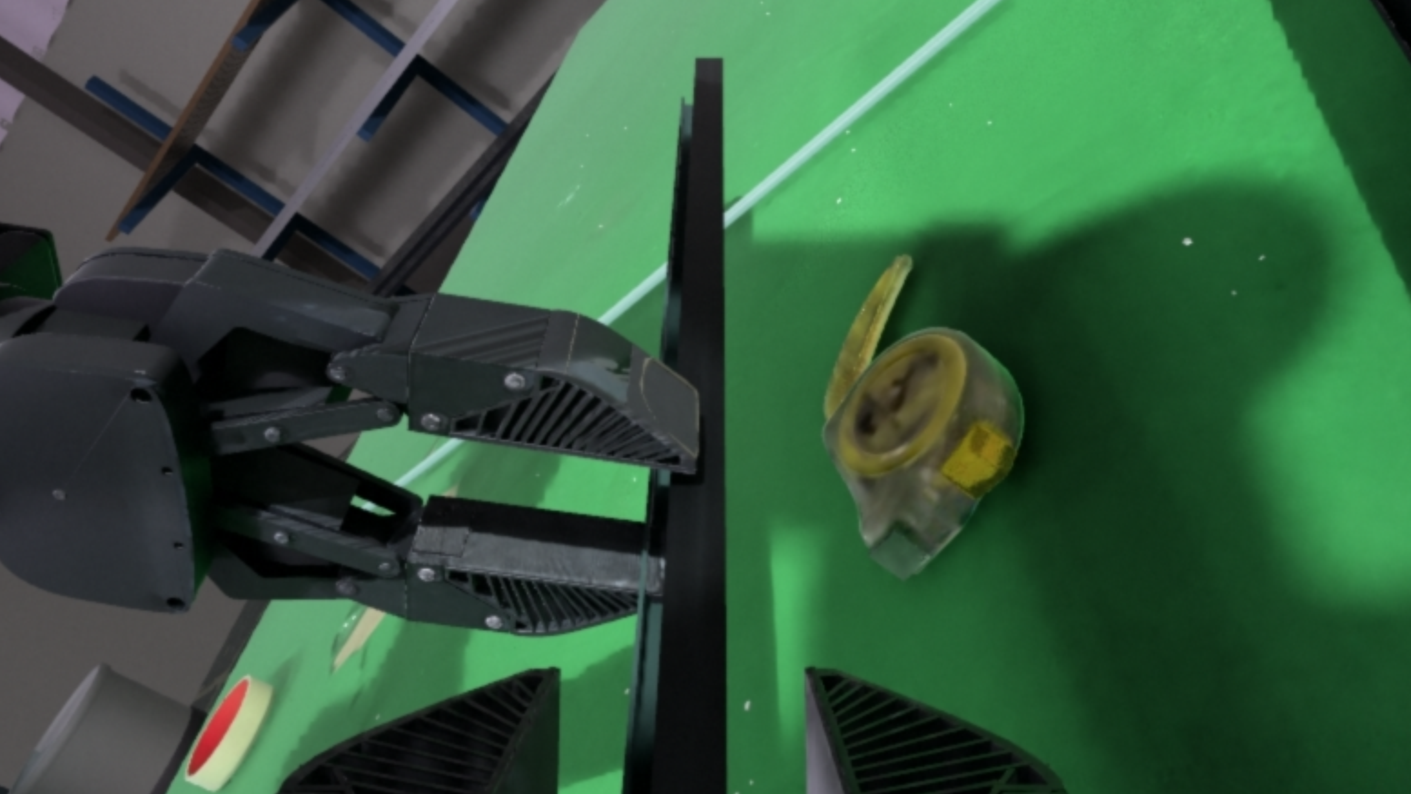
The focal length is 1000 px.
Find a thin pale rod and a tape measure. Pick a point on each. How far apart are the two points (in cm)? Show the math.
Thin pale rod: pixel (901, 69), depth ≈ 51.4 cm
Tape measure: pixel (888, 413), depth ≈ 31.4 cm
Gap across the image ≈ 16.3 cm
Depth gap = 51.4 − 31.4 = 20.0 cm
Distance = √(gap across the image² + depth gap²) = √(16.3² + 20.0²) = 25.8 cm
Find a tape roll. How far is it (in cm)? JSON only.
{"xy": [249, 693], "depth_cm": 75.2}
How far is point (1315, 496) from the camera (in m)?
0.219
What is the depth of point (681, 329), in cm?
30.5
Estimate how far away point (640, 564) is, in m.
0.276
